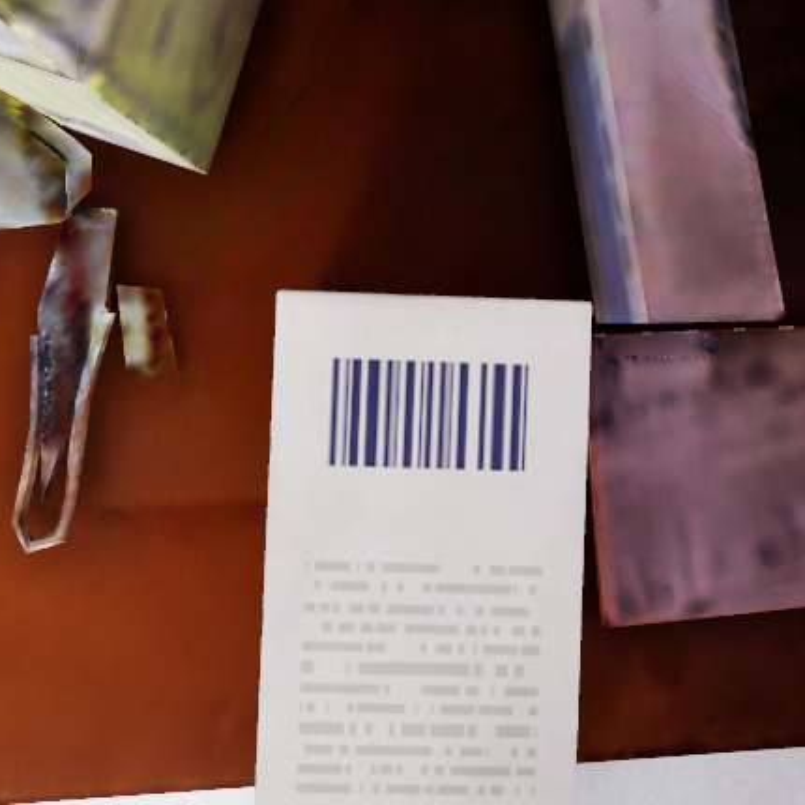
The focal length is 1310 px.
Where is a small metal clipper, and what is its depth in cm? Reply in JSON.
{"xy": [77, 313], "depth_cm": 25.0}
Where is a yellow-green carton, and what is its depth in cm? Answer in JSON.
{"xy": [113, 25], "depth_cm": 16.5}
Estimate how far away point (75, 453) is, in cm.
24.6
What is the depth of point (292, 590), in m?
0.196
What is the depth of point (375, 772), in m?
0.196
